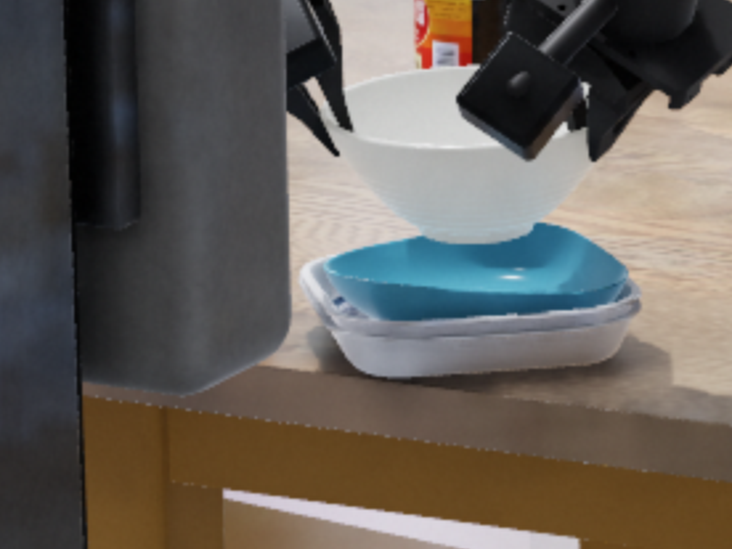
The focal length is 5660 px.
depth of pixel 547,348 ... 2.6 m.
pixel 513,383 range from camera ... 2.6 m.
the blue white patterned plate at 473,348 depth (from camera) ... 2.6 m.
pixel 160,234 depth from viewpoint ... 2.4 m.
